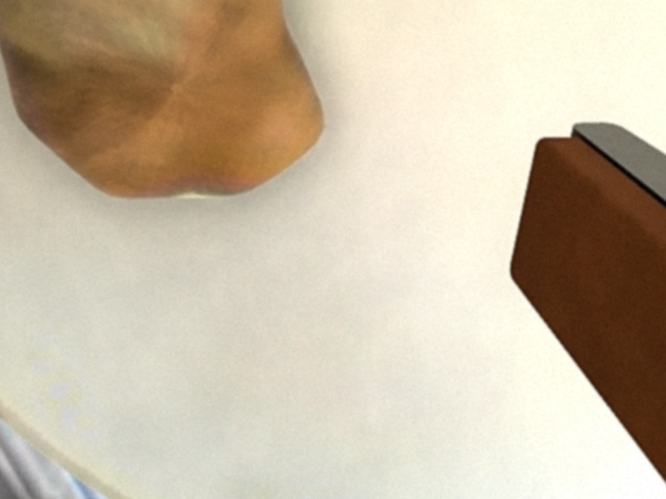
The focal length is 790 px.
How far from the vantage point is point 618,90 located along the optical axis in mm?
147

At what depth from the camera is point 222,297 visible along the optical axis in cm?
15.3

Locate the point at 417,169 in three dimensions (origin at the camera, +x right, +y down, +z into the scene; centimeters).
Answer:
(1.4, -1.5, 14.7)

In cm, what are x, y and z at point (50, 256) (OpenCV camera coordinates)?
(-5.2, 0.2, 14.0)

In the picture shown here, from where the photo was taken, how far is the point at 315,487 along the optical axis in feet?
0.605

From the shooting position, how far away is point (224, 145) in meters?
0.115

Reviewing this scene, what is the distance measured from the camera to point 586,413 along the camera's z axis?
7.35 inches

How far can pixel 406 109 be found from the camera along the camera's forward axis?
141 millimetres

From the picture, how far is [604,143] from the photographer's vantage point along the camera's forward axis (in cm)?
7.1

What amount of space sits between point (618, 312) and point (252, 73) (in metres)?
0.061

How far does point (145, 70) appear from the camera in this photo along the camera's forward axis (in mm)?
104

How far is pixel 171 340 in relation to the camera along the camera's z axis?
156 millimetres

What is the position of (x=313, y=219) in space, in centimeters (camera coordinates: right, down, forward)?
(-0.4, -0.6, 14.8)
